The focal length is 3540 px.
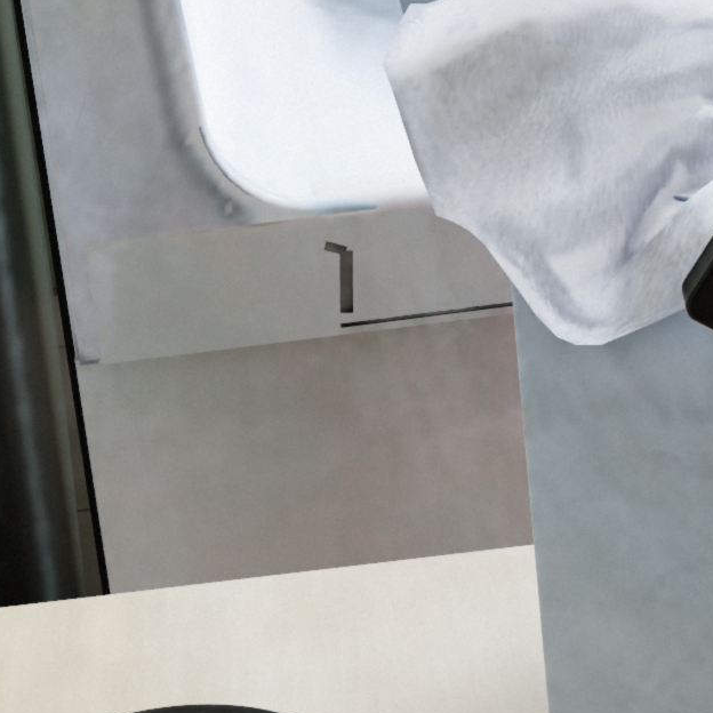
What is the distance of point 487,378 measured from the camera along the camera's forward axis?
98.0 centimetres

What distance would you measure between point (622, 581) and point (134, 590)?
1.289 feet

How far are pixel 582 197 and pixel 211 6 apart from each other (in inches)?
19.96

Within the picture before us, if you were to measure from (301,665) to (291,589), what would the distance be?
3.5 centimetres

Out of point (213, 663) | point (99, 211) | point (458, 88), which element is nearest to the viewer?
point (458, 88)

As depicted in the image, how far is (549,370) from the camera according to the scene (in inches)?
24.20

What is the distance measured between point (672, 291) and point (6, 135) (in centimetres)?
151.5

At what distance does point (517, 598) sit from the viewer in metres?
0.743

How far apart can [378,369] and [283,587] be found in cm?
22.4

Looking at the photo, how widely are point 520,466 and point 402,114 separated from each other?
1.325 feet

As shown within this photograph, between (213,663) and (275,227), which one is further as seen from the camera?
(275,227)

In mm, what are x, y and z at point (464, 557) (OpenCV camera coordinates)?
(23, 43, 763)

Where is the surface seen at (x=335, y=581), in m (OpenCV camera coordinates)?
(-0.005, 0.048, 0.759)

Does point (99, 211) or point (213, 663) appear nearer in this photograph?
point (213, 663)

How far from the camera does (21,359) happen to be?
191.1 centimetres

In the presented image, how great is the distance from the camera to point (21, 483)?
1.764m

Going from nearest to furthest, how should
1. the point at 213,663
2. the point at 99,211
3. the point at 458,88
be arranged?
the point at 458,88 → the point at 213,663 → the point at 99,211

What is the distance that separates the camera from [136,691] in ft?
2.370

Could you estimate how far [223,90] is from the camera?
39.74 inches

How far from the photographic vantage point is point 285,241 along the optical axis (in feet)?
3.148

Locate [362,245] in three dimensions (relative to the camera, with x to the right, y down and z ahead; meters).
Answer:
(0.002, -0.030, 0.961)

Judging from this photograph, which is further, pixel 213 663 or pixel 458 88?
pixel 213 663

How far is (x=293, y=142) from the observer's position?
1000mm
